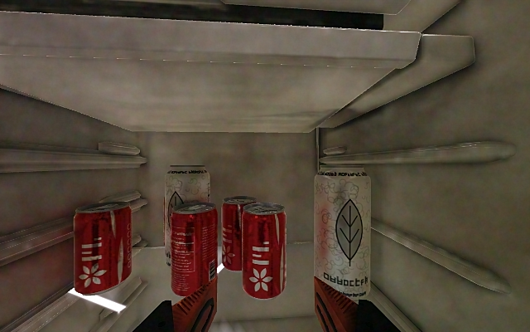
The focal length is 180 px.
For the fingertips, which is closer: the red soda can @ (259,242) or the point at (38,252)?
The red soda can @ (259,242).
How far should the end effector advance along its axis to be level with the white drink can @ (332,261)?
~0.057m.
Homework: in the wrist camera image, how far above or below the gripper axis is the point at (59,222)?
Up 0.043m.
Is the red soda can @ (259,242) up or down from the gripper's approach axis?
Up.
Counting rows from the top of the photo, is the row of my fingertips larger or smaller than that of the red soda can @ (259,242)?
Larger.
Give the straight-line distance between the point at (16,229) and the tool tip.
~0.253m.
